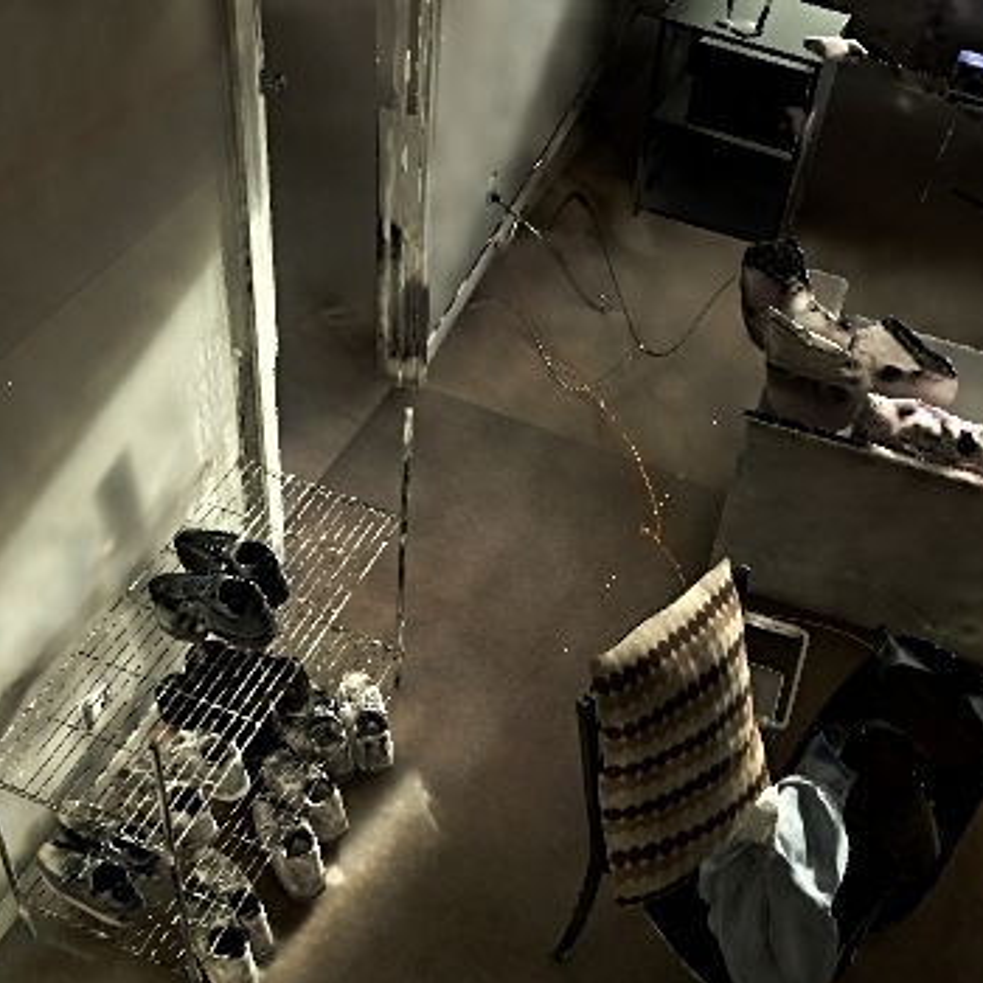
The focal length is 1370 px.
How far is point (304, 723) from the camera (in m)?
3.111
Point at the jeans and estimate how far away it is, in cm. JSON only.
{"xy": [765, 925], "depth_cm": 241.7}
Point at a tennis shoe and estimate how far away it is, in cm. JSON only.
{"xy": [293, 866], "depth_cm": 289.6}
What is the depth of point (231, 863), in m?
2.939
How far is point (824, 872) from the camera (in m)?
2.495
